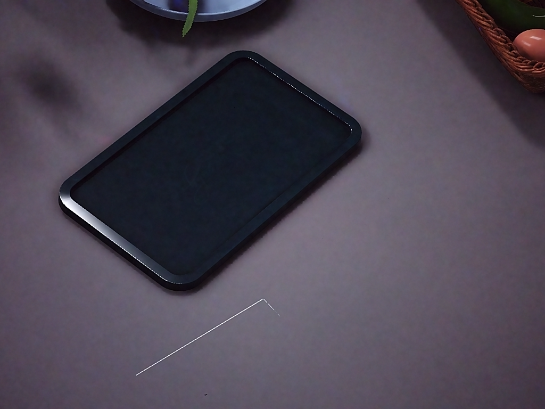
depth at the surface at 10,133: 187 centimeters
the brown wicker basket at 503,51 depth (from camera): 190 centimeters
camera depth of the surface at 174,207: 182 centimeters
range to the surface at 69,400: 168 centimeters
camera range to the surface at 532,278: 181 centimeters
